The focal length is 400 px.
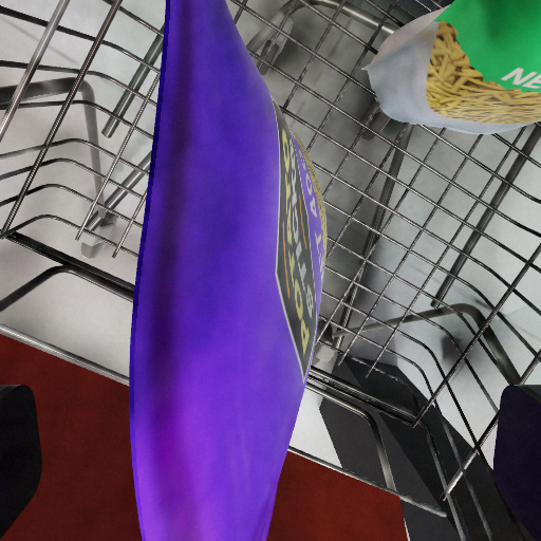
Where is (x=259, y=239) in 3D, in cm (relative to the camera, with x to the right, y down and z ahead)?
(-0.3, -0.7, 9.5)

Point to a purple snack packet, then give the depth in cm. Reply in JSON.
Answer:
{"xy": [231, 346], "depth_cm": 9.0}

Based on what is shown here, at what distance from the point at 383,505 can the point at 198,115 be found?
26.7 centimetres

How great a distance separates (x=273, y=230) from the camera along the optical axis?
103 millimetres

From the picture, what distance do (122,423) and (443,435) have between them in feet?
1.856

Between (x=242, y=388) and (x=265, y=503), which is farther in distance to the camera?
(x=265, y=503)

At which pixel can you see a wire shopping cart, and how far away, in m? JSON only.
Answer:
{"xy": [273, 32], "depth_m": 0.605}

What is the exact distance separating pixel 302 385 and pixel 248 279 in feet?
0.193

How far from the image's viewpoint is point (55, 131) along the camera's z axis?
0.256m

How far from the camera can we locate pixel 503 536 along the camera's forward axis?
1.403ft

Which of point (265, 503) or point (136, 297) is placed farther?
point (265, 503)

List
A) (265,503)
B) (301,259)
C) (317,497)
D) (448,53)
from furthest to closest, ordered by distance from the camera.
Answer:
1. (317,497)
2. (448,53)
3. (301,259)
4. (265,503)

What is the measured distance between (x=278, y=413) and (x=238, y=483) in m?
0.021

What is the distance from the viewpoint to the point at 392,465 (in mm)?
555

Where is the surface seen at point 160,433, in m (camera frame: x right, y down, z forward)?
(-0.020, 0.030, 0.074)

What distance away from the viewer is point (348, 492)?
0.801 feet

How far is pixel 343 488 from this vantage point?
0.803 ft

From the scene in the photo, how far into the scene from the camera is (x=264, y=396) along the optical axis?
106 millimetres

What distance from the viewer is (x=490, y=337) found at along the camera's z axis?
12.38 inches
